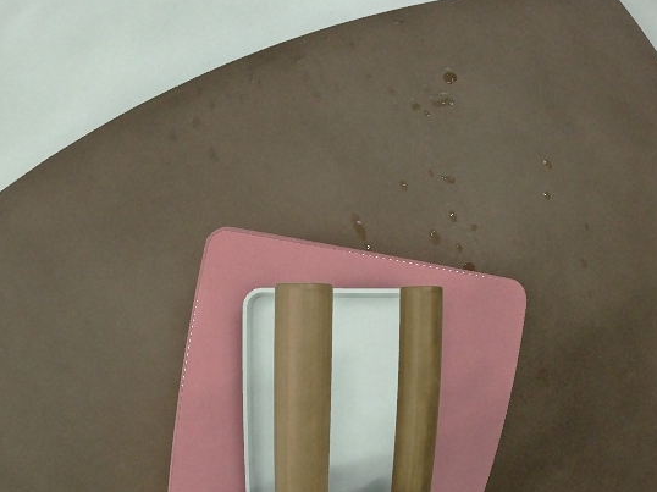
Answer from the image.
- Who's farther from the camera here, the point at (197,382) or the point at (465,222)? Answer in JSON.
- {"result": "point at (465,222)"}
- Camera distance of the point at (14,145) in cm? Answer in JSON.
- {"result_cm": 34.7}
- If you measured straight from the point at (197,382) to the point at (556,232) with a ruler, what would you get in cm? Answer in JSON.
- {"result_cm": 36.8}
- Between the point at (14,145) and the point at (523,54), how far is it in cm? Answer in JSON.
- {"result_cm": 64.4}
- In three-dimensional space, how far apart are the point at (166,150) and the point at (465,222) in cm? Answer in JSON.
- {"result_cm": 30.4}
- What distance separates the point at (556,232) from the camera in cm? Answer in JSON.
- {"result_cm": 35.5}
